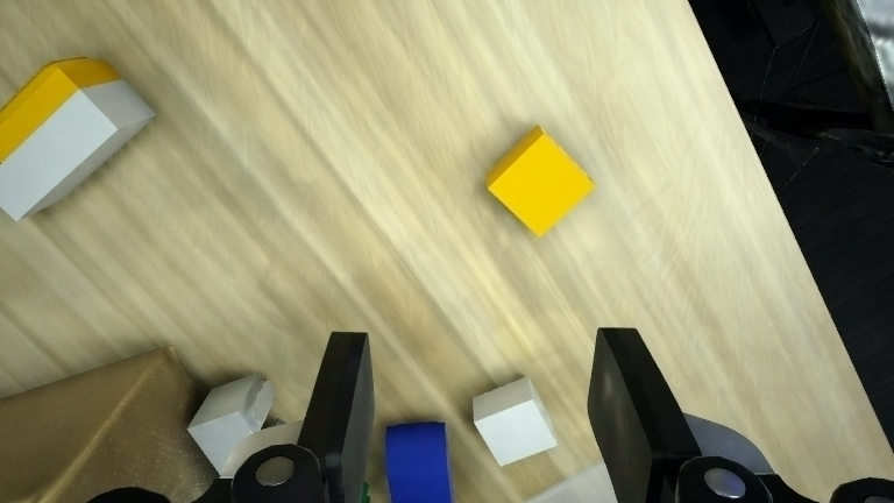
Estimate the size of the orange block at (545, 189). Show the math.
Real size ≈ 3.5 cm
Opposite edges: (509, 152), (566, 211)
Size in the image = √((566 − 509)² + (211 − 152)²) = 82 px
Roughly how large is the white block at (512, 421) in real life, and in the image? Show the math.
Real size ≈ 3.7 cm
Opposite edges: (499, 387), (526, 456)
Size in the image = √((526 − 499)² + (456 − 387)²) = 74 px
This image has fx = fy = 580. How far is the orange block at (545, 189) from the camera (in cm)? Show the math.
Depth = focal length × real size ÷ size in the image = 580 × 3.5 ÷ 82 = 24.8 cm
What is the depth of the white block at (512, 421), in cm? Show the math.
Depth = focal length × real size ÷ size in the image = 580 × 3.7 ÷ 74 = 29.0 cm
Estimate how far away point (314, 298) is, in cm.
29.0
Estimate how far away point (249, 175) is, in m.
0.27
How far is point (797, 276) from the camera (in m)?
0.28
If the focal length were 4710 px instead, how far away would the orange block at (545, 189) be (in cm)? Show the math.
Depth = focal length × real size ÷ size in the image = 4710 × 3.5 ÷ 82 = 201.0 cm
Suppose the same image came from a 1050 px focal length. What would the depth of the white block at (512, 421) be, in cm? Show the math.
Depth = focal length × real size ÷ size in the image = 1050 × 3.7 ÷ 74 = 52.5 cm
